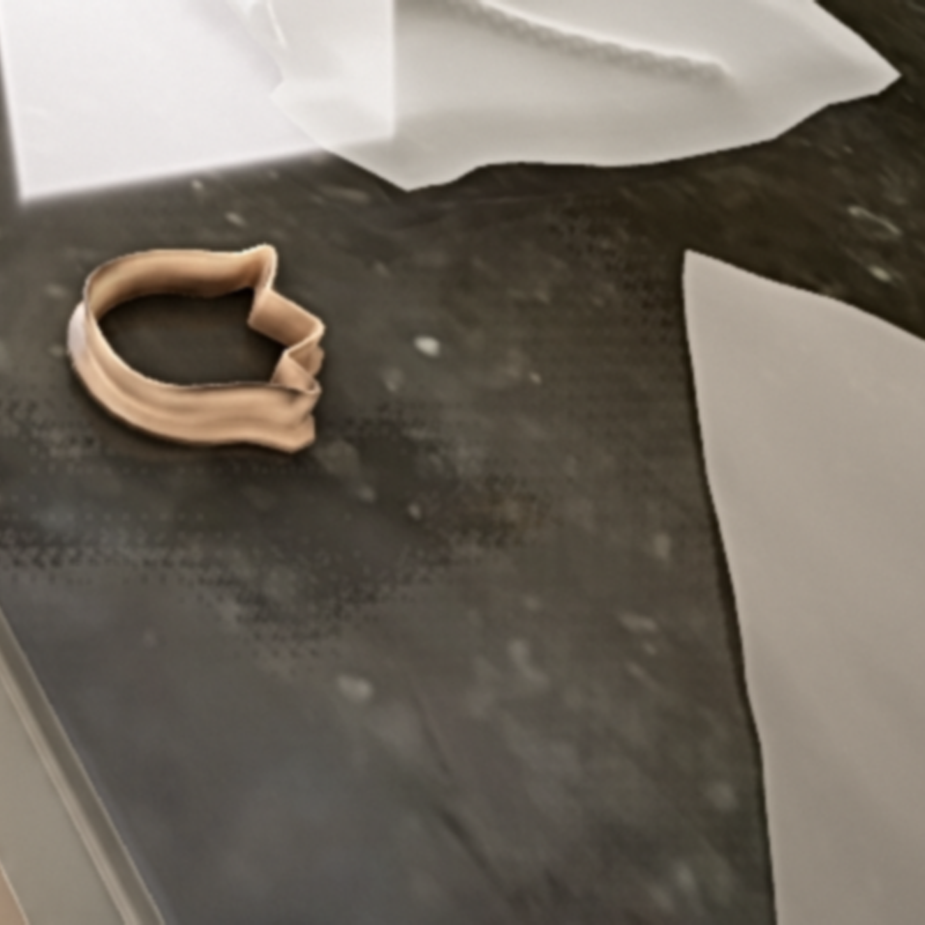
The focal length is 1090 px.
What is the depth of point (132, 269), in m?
0.223
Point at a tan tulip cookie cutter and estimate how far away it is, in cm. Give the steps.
Location: (114, 389)
Edge pixels: (67, 334), (323, 352)
Size in the image = √((323 - 67)² + (352 - 334)²) = 257 px
True size ≈ 5.4 cm
Distance from the camera = focal length × true size / size in the image = 1090 × 5.4 / 257 = 22.9 cm
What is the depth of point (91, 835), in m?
0.166
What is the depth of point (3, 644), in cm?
17.8
